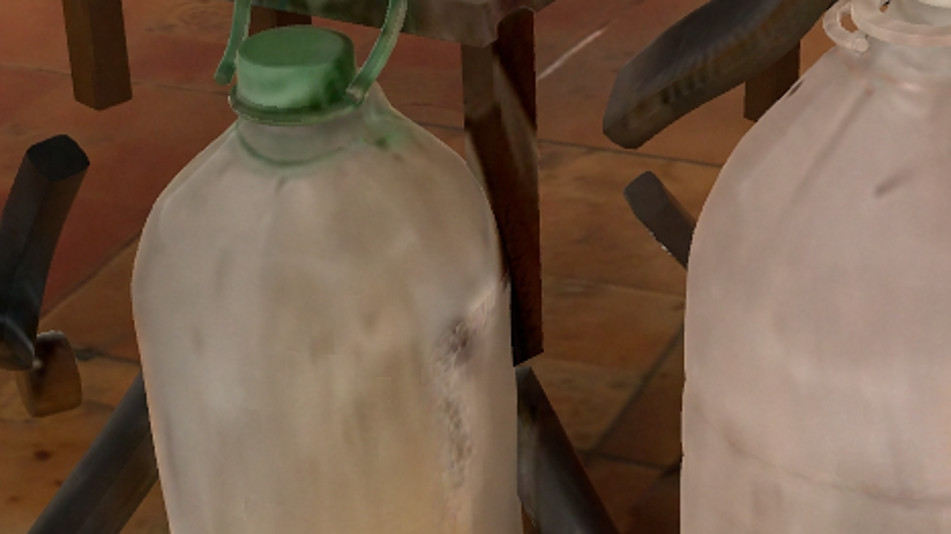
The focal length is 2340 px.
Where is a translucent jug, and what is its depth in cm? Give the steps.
Pixel: (310, 506)
Opposite edges: (138, 349), (510, 325)
Span in pixels = √((510 - 138)² + (349 - 325)²) = 373 px
Real span ≈ 16.8 cm
Distance from the camera = focal length · real span / span in pixels = 2340 · 16.8 / 373 = 105.4 cm
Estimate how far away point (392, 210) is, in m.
1.003
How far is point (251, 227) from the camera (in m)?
1.006
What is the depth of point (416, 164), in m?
1.025
